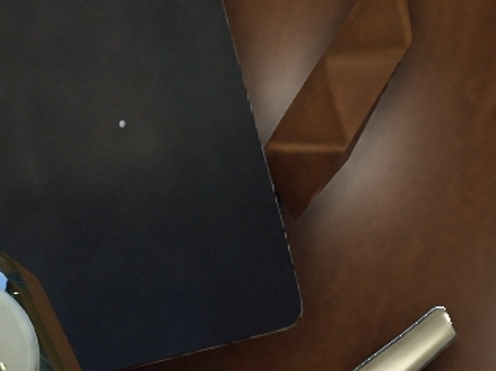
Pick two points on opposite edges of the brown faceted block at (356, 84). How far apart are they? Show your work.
Real span ≈ 2.3 cm
Edge pixels: (318, 60), (379, 99)
Span in the image = sqrt((379 - 318)^2 + (99 - 60)^2) = 72 px
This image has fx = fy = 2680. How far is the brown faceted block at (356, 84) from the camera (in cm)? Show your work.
Depth = focal length * real span / span in the image = 2680 * 2.3 / 72 = 85.6 cm
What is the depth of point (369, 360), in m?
0.83
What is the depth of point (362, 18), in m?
0.84
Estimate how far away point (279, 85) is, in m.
0.85
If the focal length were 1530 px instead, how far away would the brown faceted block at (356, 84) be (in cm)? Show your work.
Depth = focal length * real span / span in the image = 1530 * 2.3 / 72 = 48.9 cm
